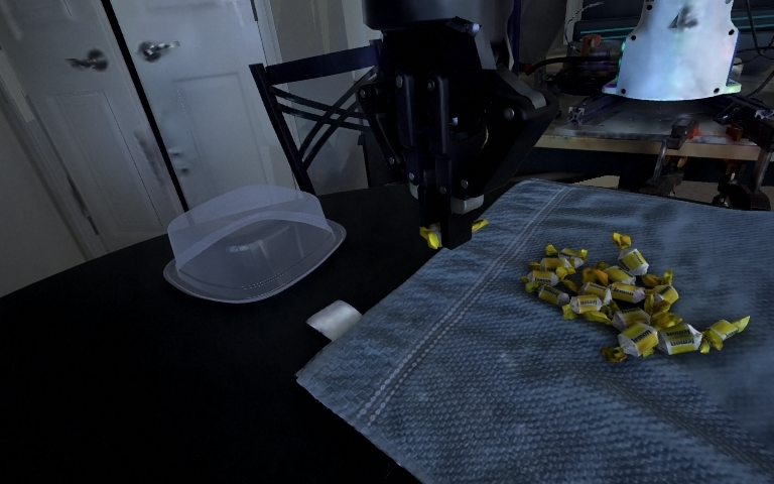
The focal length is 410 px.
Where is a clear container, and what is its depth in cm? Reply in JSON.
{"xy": [259, 233], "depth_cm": 38.6}
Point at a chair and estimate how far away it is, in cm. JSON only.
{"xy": [331, 64], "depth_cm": 120.6}
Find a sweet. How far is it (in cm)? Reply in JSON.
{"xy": [429, 233], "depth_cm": 24.8}
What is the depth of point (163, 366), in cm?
32.7
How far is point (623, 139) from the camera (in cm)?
60.9
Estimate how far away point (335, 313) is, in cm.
34.4
